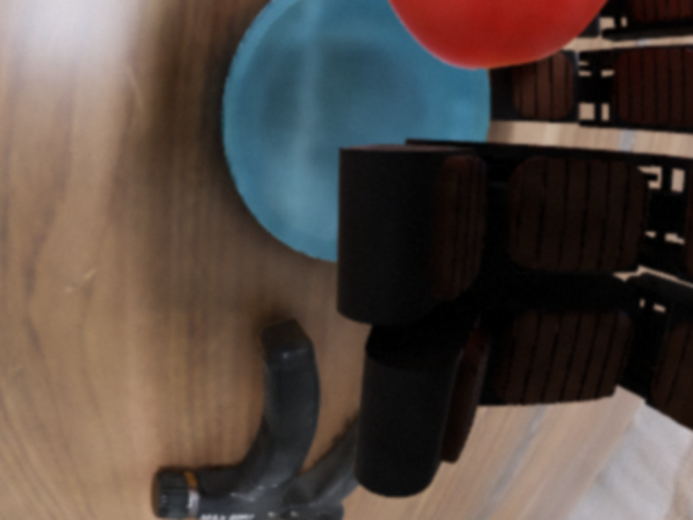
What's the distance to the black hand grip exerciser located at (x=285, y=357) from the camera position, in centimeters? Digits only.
14.6
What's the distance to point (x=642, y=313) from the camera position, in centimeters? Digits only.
8.0
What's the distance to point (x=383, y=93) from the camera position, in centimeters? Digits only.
14.5
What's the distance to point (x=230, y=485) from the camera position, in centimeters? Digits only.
17.4
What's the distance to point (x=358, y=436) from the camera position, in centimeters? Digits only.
5.6
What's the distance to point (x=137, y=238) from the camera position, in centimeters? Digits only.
13.1
